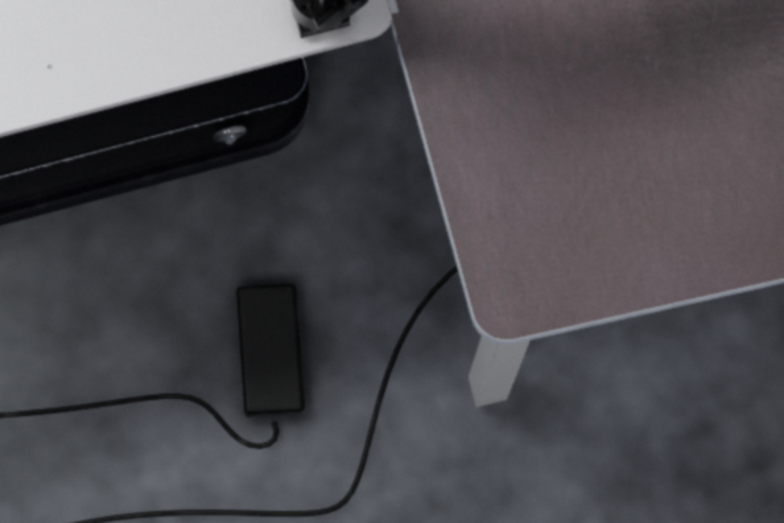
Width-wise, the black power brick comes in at 7 cm.
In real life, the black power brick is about 16 cm long.
